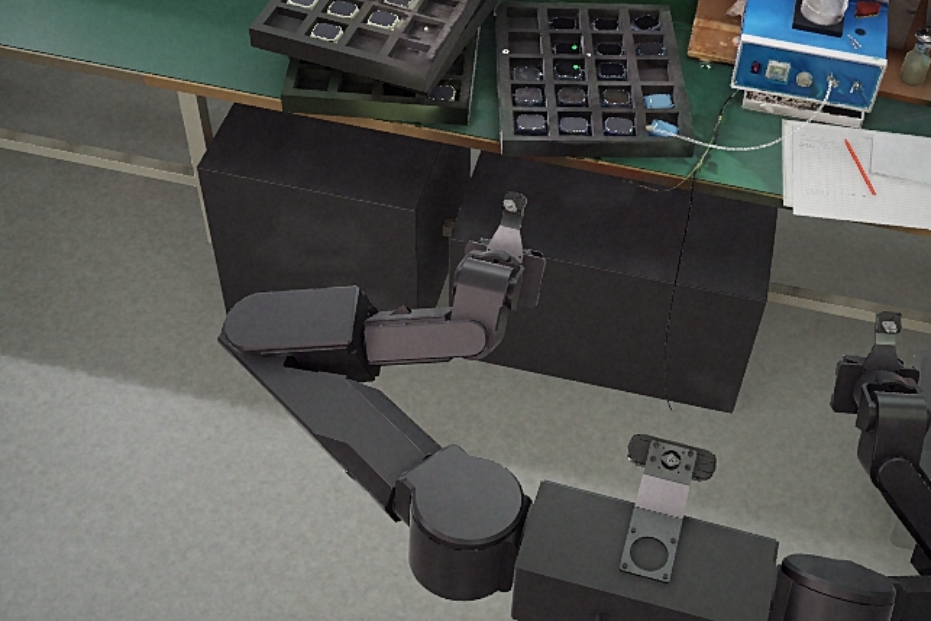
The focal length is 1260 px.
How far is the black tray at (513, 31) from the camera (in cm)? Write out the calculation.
Real size ≈ 31.9 cm
Opposite edges: (496, 79), (683, 79)
Size in the image = 683 − 496 = 187 px
Depth = focal length × real size / size in the image = 1260 × 31.9 / 187 = 214.9 cm
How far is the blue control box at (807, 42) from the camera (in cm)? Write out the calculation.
Real size ≈ 24.3 cm
Opposite edges: (740, 30), (885, 56)
Size in the image = √((885 − 740)² + (56 − 30)²) = 147 px
Depth = focal length × real size / size in the image = 1260 × 24.3 / 147 = 208.3 cm
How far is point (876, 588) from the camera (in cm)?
129.0
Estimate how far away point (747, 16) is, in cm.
211.8
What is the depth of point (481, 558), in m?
1.311
